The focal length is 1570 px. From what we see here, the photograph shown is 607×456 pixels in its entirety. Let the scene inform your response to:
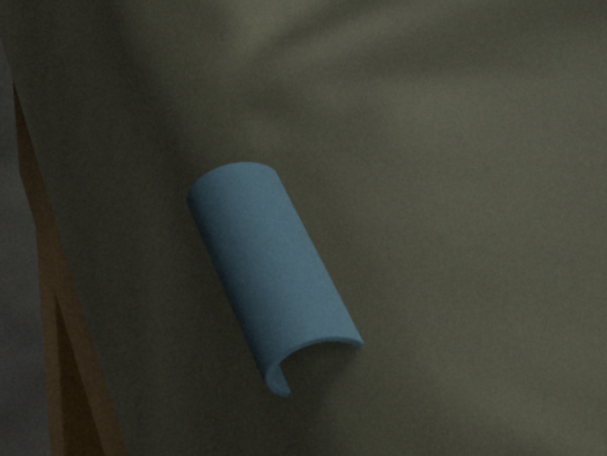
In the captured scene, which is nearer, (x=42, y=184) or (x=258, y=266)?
(x=258, y=266)

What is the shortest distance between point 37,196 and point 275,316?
403mm

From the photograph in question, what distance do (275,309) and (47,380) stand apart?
52.3cm

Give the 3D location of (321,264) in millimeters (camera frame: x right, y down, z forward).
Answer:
(3, 6, 277)

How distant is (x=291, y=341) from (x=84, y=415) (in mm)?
494

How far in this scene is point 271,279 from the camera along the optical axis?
0.270 m

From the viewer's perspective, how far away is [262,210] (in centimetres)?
28.4

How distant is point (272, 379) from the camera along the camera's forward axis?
0.857 feet

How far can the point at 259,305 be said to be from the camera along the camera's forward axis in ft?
0.876

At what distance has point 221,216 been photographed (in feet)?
0.936

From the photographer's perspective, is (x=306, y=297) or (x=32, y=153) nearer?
(x=306, y=297)

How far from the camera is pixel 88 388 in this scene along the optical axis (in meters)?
0.589

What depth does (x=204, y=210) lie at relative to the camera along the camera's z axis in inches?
11.38

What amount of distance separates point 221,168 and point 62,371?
44.0cm

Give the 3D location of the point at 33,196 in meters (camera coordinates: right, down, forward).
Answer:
(-0.114, -0.013, 0.666)

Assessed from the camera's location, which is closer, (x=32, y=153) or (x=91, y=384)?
(x=91, y=384)

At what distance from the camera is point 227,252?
10.98 inches
